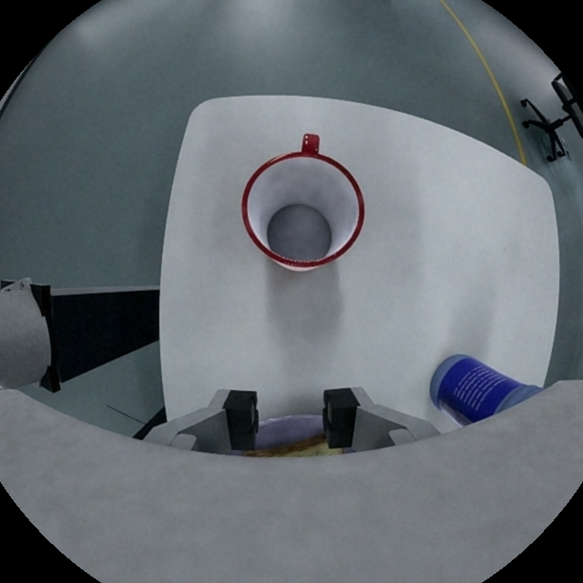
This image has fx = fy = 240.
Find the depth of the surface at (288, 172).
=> 6.0 inches
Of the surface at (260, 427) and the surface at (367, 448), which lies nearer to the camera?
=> the surface at (367, 448)
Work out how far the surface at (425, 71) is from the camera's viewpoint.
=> 33.4 inches
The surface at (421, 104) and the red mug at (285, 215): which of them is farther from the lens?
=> the surface at (421, 104)
